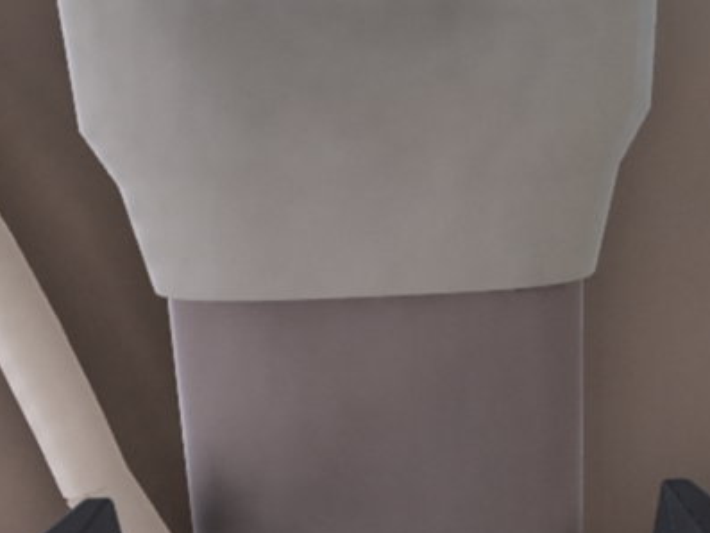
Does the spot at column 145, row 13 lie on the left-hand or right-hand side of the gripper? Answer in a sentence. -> The side of the gripper that the spot at column 145, row 13 is on is the left.
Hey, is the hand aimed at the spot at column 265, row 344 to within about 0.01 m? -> no
